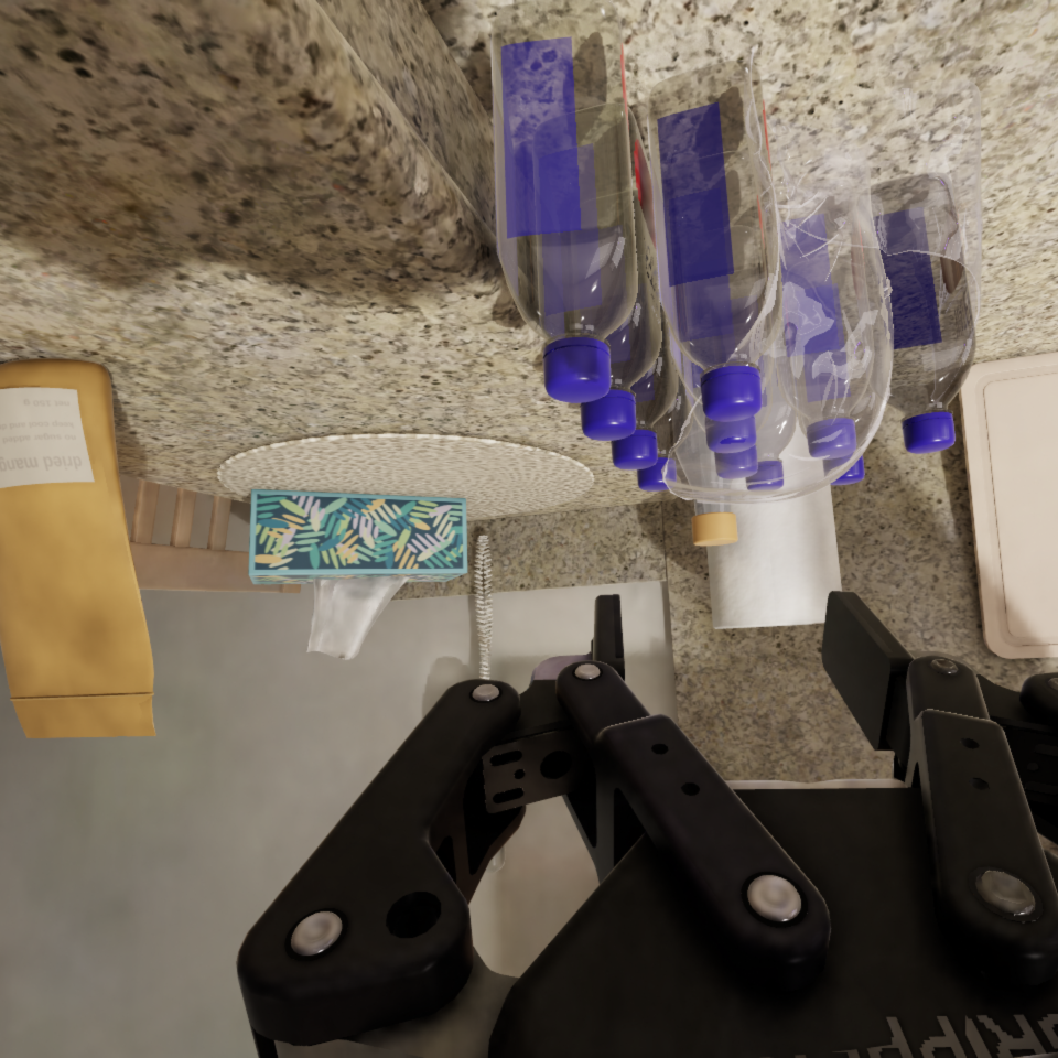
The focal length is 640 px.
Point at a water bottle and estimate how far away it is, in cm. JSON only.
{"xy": [713, 194], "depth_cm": 31.6}
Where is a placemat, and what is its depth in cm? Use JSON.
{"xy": [417, 459], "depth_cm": 59.8}
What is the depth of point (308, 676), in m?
1.026
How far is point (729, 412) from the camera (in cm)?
32.7
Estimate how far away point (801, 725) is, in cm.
80.4
